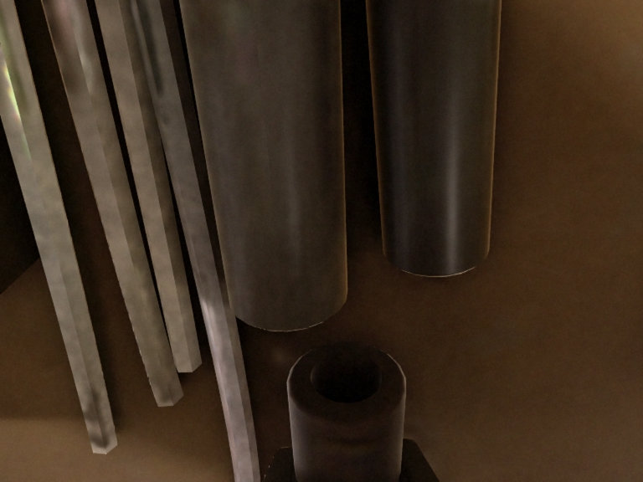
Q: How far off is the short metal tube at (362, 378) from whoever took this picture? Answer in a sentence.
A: The camera is 82 mm from the short metal tube at (362, 378).
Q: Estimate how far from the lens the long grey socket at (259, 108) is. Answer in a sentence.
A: The camera is 56 mm from the long grey socket at (259, 108).
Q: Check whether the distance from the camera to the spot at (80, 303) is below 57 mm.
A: no
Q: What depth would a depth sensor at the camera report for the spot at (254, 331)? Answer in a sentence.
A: That's 96 mm.
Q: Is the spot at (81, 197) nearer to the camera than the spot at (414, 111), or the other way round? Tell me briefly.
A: The spot at (414, 111), I think.
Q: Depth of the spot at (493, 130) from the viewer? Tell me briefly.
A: Somewhere near 65 mm.
